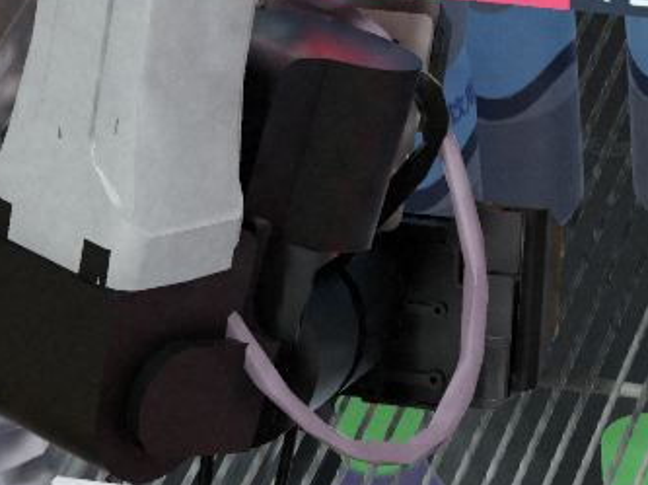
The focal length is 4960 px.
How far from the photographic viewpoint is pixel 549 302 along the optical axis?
63.97 inches

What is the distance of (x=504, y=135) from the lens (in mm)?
1744

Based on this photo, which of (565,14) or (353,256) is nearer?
(353,256)

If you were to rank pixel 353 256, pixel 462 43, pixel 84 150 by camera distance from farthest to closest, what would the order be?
pixel 462 43
pixel 353 256
pixel 84 150

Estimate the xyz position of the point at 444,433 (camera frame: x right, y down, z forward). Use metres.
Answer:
(0.036, 0.057, 1.474)

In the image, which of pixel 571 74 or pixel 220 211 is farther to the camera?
pixel 571 74

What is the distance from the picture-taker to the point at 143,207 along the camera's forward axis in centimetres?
140.2

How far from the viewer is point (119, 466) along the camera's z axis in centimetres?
143.1

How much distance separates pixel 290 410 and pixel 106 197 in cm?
9.2

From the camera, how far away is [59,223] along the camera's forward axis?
141.4 cm

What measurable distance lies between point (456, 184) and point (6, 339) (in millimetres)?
153

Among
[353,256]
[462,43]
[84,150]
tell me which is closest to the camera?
[84,150]

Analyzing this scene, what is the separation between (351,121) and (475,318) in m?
0.073

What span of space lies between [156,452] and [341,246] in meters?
0.094

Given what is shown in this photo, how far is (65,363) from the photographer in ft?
4.656

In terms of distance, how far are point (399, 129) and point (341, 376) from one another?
0.084m

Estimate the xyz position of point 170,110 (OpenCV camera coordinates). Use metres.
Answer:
(-0.043, -0.037, 1.401)

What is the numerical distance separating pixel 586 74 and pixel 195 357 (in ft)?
1.537

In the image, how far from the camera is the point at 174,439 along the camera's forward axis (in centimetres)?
143.4

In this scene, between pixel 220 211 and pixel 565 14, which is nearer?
pixel 220 211

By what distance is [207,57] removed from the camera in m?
1.406

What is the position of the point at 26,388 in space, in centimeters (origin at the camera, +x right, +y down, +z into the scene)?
(-8.6, 4.2, 143.2)

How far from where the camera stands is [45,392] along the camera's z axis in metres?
1.426
